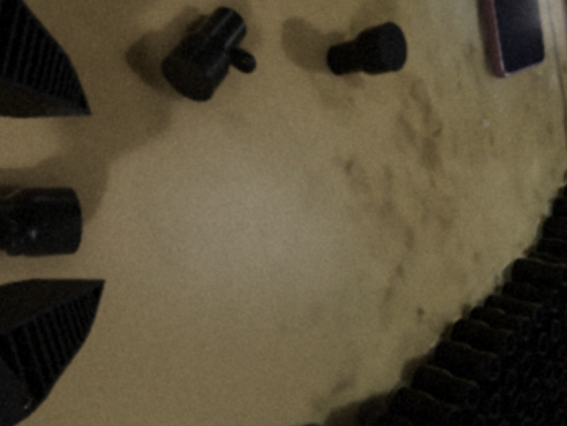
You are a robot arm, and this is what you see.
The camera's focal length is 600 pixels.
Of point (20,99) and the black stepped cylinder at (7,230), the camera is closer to point (20,99).
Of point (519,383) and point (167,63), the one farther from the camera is point (519,383).
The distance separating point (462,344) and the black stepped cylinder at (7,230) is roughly 32.2 cm.
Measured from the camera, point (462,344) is 42.0 cm away.
